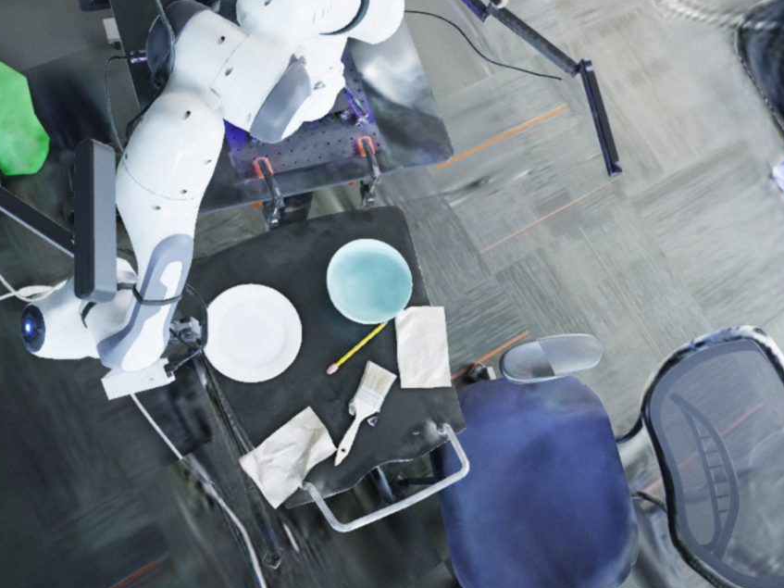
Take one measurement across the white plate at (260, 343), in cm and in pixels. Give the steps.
Real size ≈ 19.0 cm
Endpoints: (249, 382), (258, 284)
Size in the image = √((258 - 249)² + (382 - 284)²) = 98 px
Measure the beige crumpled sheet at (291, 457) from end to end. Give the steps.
Real size ≈ 15.7 cm
Endpoints: (256, 484), (327, 430)
Size in the image = √((327 - 256)² + (484 - 430)²) = 89 px
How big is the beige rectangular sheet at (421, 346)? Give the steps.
Real size ≈ 16.5 cm
Endpoints: (418, 306), (425, 387)
Size in the image = √((425 - 418)² + (387 - 306)²) = 81 px
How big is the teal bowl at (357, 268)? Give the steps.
Real size ≈ 16.8 cm
Endpoints: (369, 238), (369, 323)
Size in the image = 323 - 238 = 85 px
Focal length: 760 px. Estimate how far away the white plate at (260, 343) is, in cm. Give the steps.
Depth = focal length × real size / size in the image = 760 × 19.0 / 98 = 147.3 cm
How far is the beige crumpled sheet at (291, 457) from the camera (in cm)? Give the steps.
Depth = focal length × real size / size in the image = 760 × 15.7 / 89 = 134.1 cm
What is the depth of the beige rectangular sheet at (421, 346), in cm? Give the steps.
Depth = focal length × real size / size in the image = 760 × 16.5 / 81 = 154.8 cm
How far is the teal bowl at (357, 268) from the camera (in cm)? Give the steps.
Depth = focal length × real size / size in the image = 760 × 16.8 / 85 = 150.2 cm
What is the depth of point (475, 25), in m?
2.685
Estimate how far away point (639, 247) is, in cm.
256.7
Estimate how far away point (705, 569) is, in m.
1.634
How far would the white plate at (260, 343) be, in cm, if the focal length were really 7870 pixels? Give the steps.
Depth = focal length × real size / size in the image = 7870 × 19.0 / 98 = 1525.8 cm
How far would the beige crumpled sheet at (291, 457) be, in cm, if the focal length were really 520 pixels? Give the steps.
Depth = focal length × real size / size in the image = 520 × 15.7 / 89 = 91.7 cm
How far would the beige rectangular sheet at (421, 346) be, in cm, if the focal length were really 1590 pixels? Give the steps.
Depth = focal length × real size / size in the image = 1590 × 16.5 / 81 = 323.9 cm
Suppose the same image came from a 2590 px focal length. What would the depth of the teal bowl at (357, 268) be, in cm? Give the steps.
Depth = focal length × real size / size in the image = 2590 × 16.8 / 85 = 511.9 cm
